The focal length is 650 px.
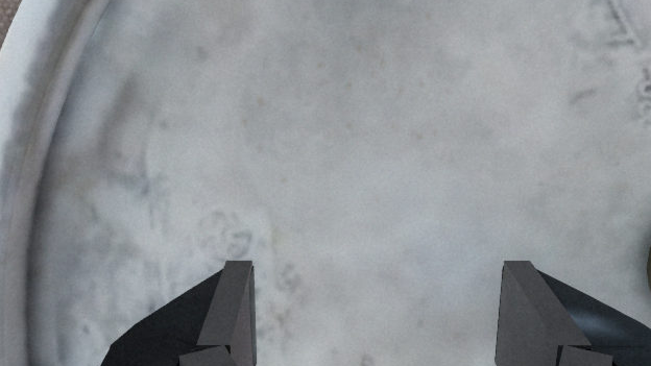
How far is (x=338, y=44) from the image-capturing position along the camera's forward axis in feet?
0.64

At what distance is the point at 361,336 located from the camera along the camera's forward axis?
21.6cm

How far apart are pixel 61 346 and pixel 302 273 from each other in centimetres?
8.3

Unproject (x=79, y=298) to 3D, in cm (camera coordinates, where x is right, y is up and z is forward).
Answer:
(-8.0, -3.8, 21.1)

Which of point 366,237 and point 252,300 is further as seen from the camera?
point 366,237

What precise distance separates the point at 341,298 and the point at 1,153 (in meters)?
0.11

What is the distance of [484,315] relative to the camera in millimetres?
216

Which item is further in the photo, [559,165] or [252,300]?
[559,165]

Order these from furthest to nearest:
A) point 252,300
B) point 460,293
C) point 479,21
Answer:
point 460,293 → point 479,21 → point 252,300

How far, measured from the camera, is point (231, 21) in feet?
0.63

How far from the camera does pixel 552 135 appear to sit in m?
0.20

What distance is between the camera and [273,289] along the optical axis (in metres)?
0.21

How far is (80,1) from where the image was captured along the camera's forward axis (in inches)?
6.88

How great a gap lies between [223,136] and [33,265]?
0.07 metres

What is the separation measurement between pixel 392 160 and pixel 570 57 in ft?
0.20

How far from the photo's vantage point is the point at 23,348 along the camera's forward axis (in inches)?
8.29

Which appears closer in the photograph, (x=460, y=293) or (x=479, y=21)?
(x=479, y=21)

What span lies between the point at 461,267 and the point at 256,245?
67 millimetres

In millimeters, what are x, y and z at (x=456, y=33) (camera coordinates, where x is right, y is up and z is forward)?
(40, 45, 194)

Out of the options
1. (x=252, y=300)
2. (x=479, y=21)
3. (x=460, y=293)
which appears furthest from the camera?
(x=460, y=293)

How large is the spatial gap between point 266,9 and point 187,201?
0.07 m

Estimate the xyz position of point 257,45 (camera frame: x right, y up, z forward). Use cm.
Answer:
(-2.1, 4.2, 19.5)

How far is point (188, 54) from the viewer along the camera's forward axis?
19.5 cm
